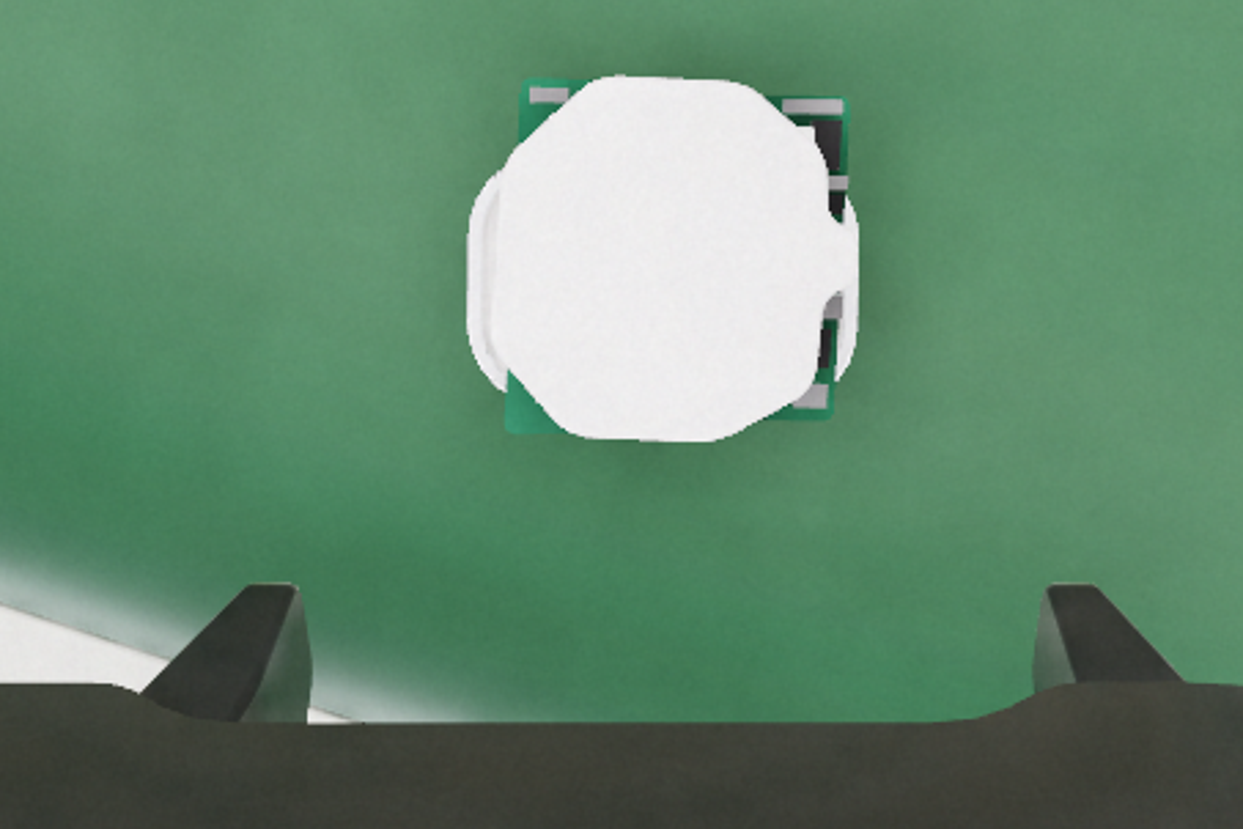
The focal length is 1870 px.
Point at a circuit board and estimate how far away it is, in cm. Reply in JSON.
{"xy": [646, 300], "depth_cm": 19.2}
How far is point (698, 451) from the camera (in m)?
0.247
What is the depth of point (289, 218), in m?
0.245
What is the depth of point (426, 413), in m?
0.246
